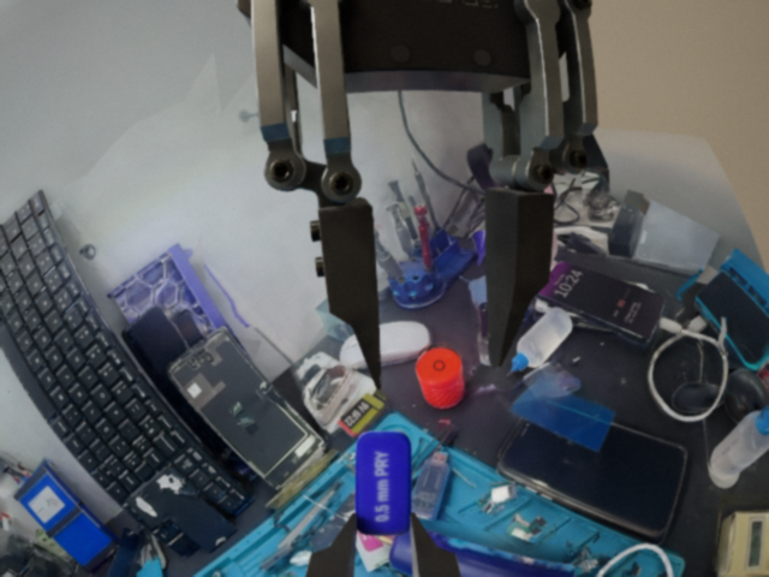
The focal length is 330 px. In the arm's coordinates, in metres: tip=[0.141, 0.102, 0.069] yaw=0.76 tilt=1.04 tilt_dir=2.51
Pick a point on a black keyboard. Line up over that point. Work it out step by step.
Black keyboard: pixel (41, 350)
Where the gripper would land: (426, 553)
Gap right in the image ≈ -0.281 m
Gap up in the image ≈ 0.069 m
Image right, in the arm's axes = (cos(yaw), sin(yaw)) = (cos(0.76), sin(0.76)) = (0.725, 0.689)
Image up, in the arm's axes = (-sin(yaw), cos(yaw)) = (-0.689, 0.725)
Move = gap right · image right + gap up · image up = -0.281 · (0.725, 0.689) + 0.069 · (-0.689, 0.725) = (-0.251, -0.144) m
New position = tip + move = (0.141, 0.102) + (-0.251, -0.144) = (-0.110, -0.042) m
Length of the move = √((-0.251)² + (-0.144)²) = 0.289 m
Lined up to begin with (within 0.02 m)? 0.289 ≥ 0.02, so no
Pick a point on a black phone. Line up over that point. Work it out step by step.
Black phone: pixel (631, 480)
Where the gripper would land: (426, 553)
Gap right in the image ≈ 0.155 m
Gap up in the image ≈ 0.018 m
Image right, in the arm's axes = (cos(yaw), sin(yaw)) = (cos(0.76), sin(0.76)) = (0.725, 0.689)
Image up, in the arm's axes = (-sin(yaw), cos(yaw)) = (-0.689, 0.725)
Move = gap right · image right + gap up · image up = 0.155 · (0.725, 0.689) + 0.018 · (-0.689, 0.725) = (0.100, 0.120) m
New position = tip + move = (0.141, 0.102) + (0.100, 0.120) = (0.241, 0.222) m
Length of the move = √(0.100² + 0.120²) = 0.156 m
Lined up to begin with (within 0.02 m)? 0.156 ≥ 0.02, so no
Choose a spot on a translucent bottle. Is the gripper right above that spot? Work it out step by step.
Translucent bottle: pixel (725, 446)
Where the gripper would land: (426, 553)
Gap right in the image ≈ 0.233 m
Gap up in the image ≈ 0.000 m
Image right, in the arm's axes = (cos(yaw), sin(yaw)) = (cos(0.76), sin(0.76)) = (0.725, 0.689)
Image up, in the arm's axes = (-sin(yaw), cos(yaw)) = (-0.689, 0.725)
Move = gap right · image right + gap up · image up = 0.233 · (0.725, 0.689) + 0.000 · (-0.689, 0.725) = (0.169, 0.161) m
New position = tip + move = (0.141, 0.102) + (0.169, 0.161) = (0.310, 0.263) m
Length of the move = √(0.169² + 0.161²) = 0.233 m
Lined up (within 0.02 m)? 0.233 ≥ 0.02, so no
